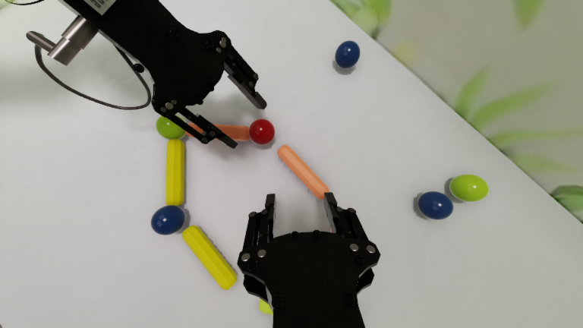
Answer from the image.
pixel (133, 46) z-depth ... 5 inches.
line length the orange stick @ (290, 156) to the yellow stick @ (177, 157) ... 6 inches.
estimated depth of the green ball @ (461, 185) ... 8 inches.
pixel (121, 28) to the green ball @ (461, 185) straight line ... 14 inches.
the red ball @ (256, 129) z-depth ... 8 inches.
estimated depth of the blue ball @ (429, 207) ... 8 inches.
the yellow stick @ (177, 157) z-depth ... 9 inches.
